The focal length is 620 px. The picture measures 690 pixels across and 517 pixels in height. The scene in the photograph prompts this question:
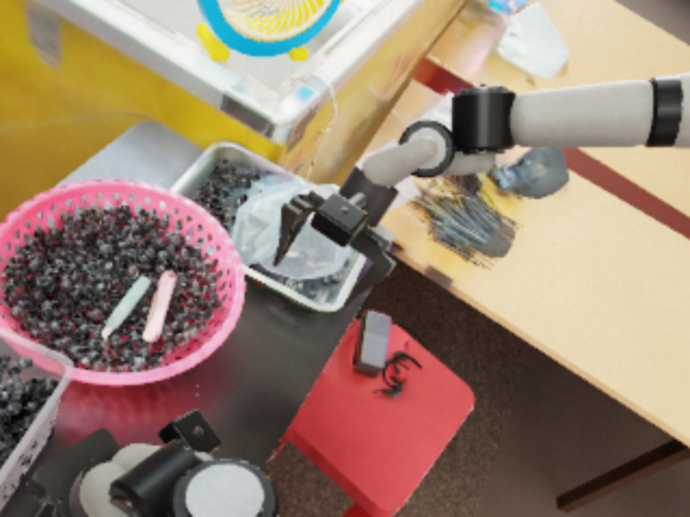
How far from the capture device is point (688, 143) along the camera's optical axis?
591 millimetres

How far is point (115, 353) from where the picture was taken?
29.88 inches

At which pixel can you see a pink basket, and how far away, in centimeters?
(87, 187), 81.8 centimeters

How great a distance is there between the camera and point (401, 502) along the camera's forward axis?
1.072 metres

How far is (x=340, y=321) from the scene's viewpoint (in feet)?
3.083

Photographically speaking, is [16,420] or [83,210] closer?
[16,420]

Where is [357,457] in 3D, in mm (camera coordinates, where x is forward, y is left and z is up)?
(1096, -22, -362)

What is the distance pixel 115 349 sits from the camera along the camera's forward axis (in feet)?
2.491

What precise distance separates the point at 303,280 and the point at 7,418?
0.478 metres

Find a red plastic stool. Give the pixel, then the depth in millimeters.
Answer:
(370,459), 1102 millimeters

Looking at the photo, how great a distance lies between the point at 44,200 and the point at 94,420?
29.0cm

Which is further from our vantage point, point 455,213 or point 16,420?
point 455,213

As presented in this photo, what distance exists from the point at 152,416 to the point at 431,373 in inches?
26.13

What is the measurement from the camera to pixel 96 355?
74.1 centimetres

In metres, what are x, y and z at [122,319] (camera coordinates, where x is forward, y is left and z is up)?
(0.779, 0.290, -0.079)

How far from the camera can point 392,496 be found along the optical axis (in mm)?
1073

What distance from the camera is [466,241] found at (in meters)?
1.460

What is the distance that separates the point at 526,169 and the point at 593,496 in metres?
0.878

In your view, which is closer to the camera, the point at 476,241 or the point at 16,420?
the point at 16,420
